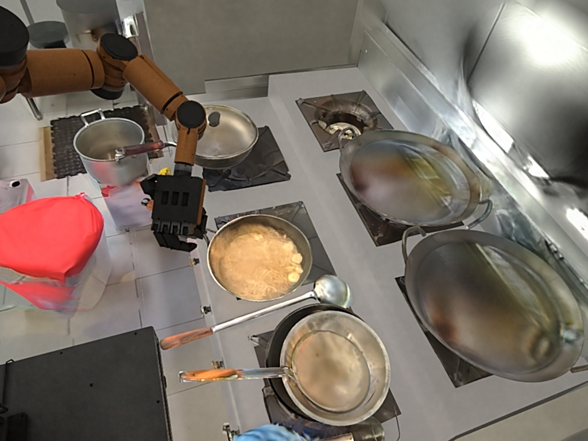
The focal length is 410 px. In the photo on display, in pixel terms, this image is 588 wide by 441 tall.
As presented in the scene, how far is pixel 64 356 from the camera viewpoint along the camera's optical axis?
4.495 feet

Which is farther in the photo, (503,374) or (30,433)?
(30,433)

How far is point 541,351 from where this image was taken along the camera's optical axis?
90.9 cm

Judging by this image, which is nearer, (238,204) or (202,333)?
(202,333)

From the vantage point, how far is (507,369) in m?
0.875

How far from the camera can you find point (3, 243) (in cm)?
159.8

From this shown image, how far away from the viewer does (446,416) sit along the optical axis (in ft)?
2.918

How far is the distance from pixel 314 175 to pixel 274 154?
8.53 inches

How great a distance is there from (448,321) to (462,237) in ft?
0.871

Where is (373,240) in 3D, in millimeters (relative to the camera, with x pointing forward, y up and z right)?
(1171, -58, 228)

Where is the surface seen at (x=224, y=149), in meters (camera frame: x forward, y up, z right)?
(1.342, 0.233, -0.229)

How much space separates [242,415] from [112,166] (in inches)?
50.81

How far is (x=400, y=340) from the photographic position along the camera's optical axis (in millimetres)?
1023

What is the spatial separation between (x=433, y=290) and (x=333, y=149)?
61.4 cm

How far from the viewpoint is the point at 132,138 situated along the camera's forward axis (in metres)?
2.023

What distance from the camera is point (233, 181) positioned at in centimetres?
141.2

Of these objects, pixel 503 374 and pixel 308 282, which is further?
pixel 308 282
